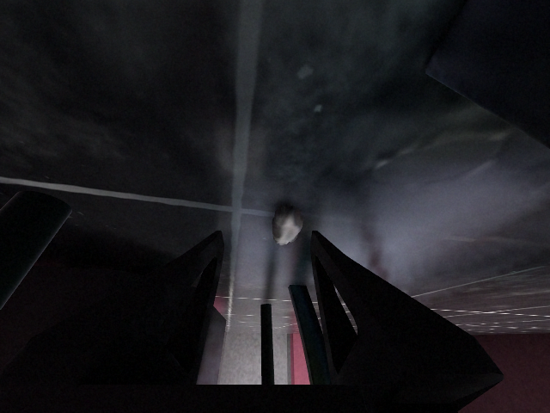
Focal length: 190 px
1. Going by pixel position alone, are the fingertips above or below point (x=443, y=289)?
above
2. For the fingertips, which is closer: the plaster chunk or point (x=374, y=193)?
the plaster chunk
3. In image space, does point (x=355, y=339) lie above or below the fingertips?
below
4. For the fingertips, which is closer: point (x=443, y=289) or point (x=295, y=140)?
point (x=295, y=140)
